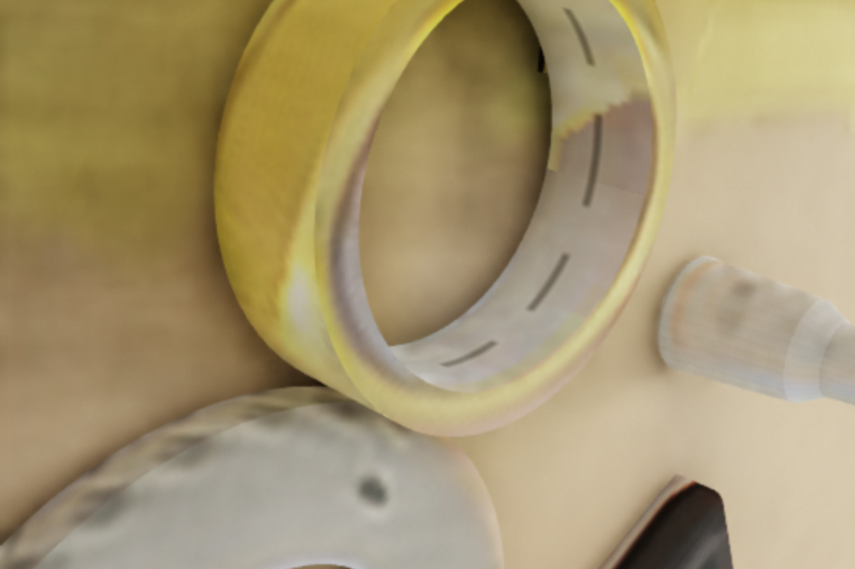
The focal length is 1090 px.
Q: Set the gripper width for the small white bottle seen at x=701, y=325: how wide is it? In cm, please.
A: Around 2.9 cm, I'd say.
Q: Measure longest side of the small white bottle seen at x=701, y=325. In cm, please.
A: Somewhere around 4.3 cm.
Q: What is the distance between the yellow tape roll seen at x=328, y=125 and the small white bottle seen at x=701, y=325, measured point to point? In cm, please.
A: Roughly 15.0 cm.
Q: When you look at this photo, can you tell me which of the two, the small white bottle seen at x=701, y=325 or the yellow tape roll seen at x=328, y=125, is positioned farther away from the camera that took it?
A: The more distant is the small white bottle.
